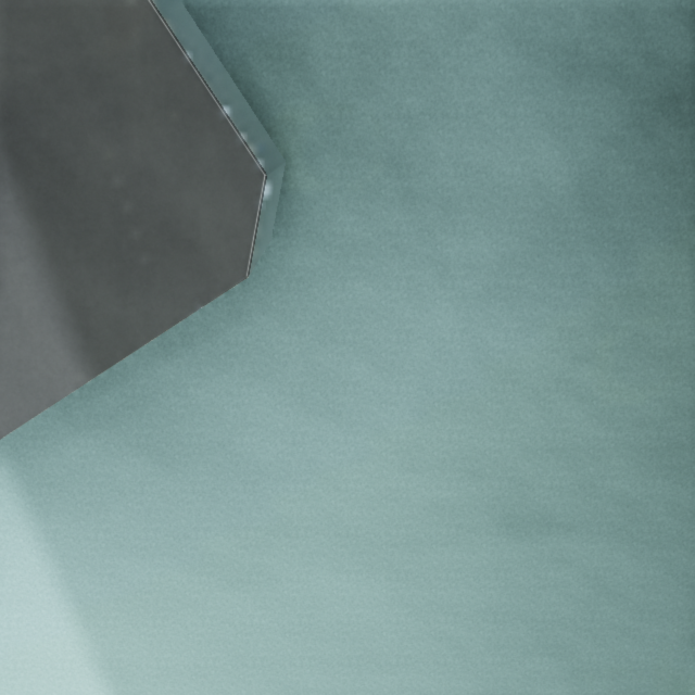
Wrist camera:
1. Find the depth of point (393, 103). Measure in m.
around 0.898 m
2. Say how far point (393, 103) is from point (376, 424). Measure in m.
around 0.376 m
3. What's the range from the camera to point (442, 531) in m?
around 1.040 m
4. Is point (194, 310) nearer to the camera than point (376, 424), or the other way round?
point (194, 310)
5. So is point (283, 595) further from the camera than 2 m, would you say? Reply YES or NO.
NO
